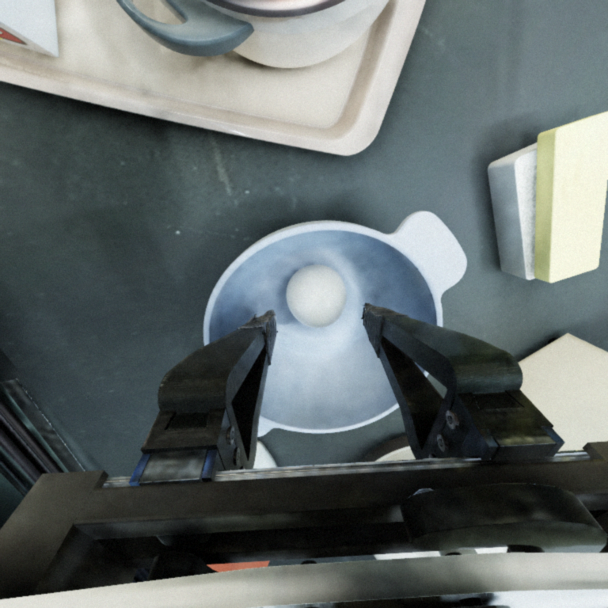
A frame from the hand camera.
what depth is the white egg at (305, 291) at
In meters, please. 0.145m
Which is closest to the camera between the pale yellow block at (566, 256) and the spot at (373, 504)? The spot at (373, 504)
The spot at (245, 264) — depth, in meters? 0.136m
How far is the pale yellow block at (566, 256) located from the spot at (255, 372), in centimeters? 17.3cm
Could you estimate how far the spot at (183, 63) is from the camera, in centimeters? 12.7cm
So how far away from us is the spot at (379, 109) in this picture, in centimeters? 12.7cm
